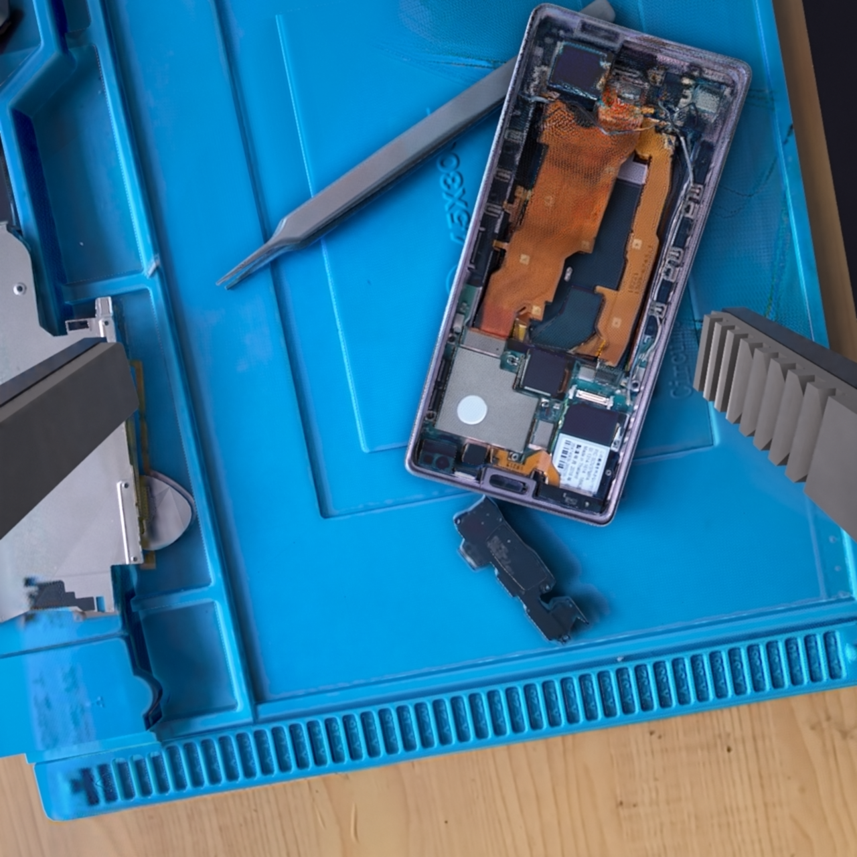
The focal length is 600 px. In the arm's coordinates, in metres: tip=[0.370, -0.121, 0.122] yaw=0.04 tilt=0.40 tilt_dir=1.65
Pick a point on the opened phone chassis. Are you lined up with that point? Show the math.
Opened phone chassis: pixel (568, 145)
Where the gripper would land: (428, 378)
Gap right in the picture ~ 0.047 m
Gap up in the picture ~ 0.072 m
Picture right, in the arm's axes = (cos(yaw), sin(yaw)) = (cos(0.04), sin(0.04)) = (0.999, 0.040)
Picture up, in the arm's axes = (-sin(yaw), cos(yaw)) = (-0.040, 0.999)
Move = gap right * picture right + gap up * picture up = 0.047 * (0.999, 0.040) + 0.072 * (-0.040, 0.999) = (0.044, 0.074) m
New position = tip + move = (0.370, -0.121) + (0.044, 0.074) = (0.414, -0.047) m
Distance to move = sqrt(0.044**2 + 0.074**2) = 0.086 m
Lined up (within 0.02 m)? 0.086 >= 0.02, so no
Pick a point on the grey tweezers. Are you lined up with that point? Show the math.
Grey tweezers: pixel (319, 207)
Where the gripper would land: (428, 378)
Gap right in the picture ~ -0.033 m
Gap up in the picture ~ 0.056 m
Picture right, in the arm's axes = (cos(yaw), sin(yaw)) = (cos(0.04), sin(0.04)) = (0.999, 0.040)
Picture up, in the arm's axes = (-sin(yaw), cos(yaw)) = (-0.040, 0.999)
Move = gap right * picture right + gap up * picture up = -0.033 * (0.999, 0.040) + 0.056 * (-0.040, 0.999) = (-0.035, 0.055) m
New position = tip + move = (0.370, -0.121) + (-0.035, 0.055) = (0.335, -0.066) m
Distance to move = sqrt((-0.035)**2 + 0.055**2) = 0.065 m
Lined up (within 0.02 m)? 0.065 >= 0.02, so no
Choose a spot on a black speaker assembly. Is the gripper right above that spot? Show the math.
Black speaker assembly: pixel (476, 523)
Where the gripper would land: (428, 378)
Gap right in the picture ~ 0.014 m
Gap up in the picture ~ -0.049 m
Picture right, in the arm's axes = (cos(yaw), sin(yaw)) = (cos(0.04), sin(0.04)) = (0.999, 0.040)
Picture up, in the arm's axes = (-sin(yaw), cos(yaw)) = (-0.040, 0.999)
Move = gap right * picture right + gap up * picture up = 0.014 * (0.999, 0.040) + (-0.049) * (-0.040, 0.999) = (0.016, -0.048) m
New position = tip + move = (0.370, -0.121) + (0.016, -0.048) = (0.386, -0.169) m
Distance to move = sqrt(0.016**2 + (-0.048)**2) = 0.051 m
Lined up (within 0.02 m)? 0.051 >= 0.02, so no
